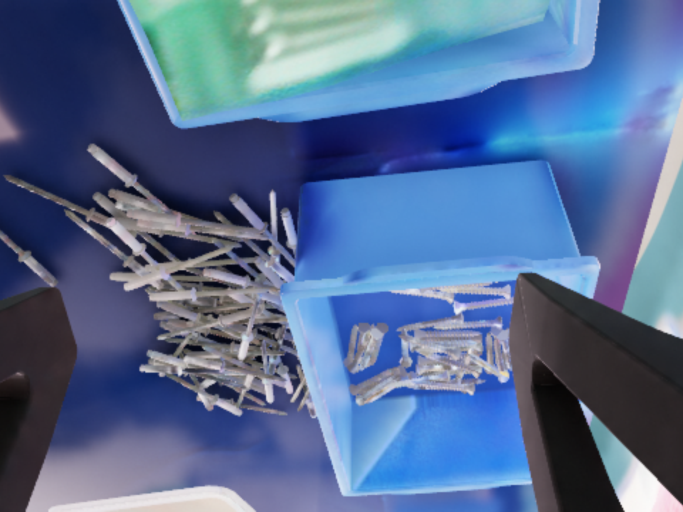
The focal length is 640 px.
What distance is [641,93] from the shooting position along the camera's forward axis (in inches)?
7.78

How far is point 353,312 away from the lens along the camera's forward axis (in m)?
0.273

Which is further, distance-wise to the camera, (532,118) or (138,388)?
(138,388)

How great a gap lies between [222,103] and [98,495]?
35.0 cm

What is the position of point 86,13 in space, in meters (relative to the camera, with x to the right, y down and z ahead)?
(-0.071, -0.068, 0.181)

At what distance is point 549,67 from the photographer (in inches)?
5.33

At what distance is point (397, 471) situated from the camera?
29.3 cm

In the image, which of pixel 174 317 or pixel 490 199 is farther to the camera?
pixel 174 317

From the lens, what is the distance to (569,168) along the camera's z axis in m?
0.219

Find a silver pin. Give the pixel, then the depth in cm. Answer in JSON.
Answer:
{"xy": [140, 251], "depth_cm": 23.6}

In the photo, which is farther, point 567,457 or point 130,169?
point 130,169

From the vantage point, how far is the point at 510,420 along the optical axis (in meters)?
0.304

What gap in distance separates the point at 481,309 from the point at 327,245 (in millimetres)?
98

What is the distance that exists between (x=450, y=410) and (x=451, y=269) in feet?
0.494

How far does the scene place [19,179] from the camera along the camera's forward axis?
223 mm

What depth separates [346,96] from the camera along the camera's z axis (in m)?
0.141

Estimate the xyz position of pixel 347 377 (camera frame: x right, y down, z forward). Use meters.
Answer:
(0.003, 0.059, 0.308)
